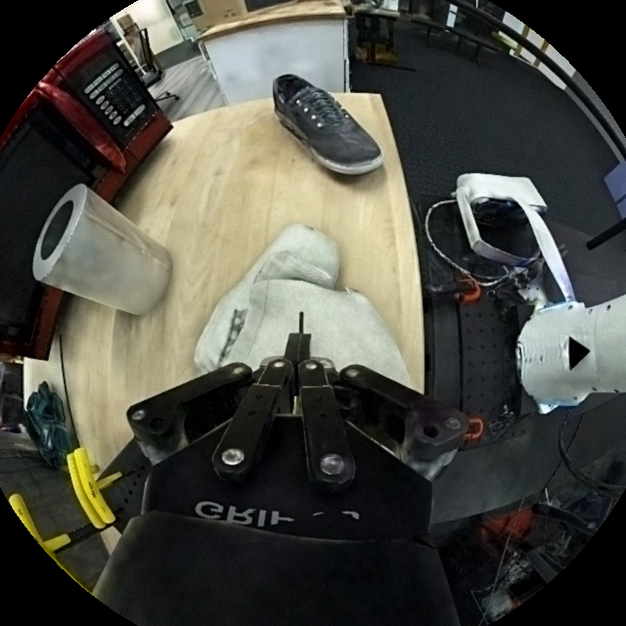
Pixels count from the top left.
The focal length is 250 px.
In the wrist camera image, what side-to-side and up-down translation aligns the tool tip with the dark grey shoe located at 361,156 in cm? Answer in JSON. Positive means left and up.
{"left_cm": -6.3, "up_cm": 16.3}
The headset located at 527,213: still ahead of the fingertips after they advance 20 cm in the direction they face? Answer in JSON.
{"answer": false}
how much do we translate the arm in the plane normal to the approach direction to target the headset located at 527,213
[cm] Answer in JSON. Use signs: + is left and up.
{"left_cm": -32.7, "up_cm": 13.0}
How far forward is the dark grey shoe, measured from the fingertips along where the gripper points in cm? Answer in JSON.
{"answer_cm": 14.2}
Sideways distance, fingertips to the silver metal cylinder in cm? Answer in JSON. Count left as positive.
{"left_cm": 18.5}
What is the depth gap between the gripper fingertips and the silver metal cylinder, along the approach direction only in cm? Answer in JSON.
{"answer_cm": 2.5}
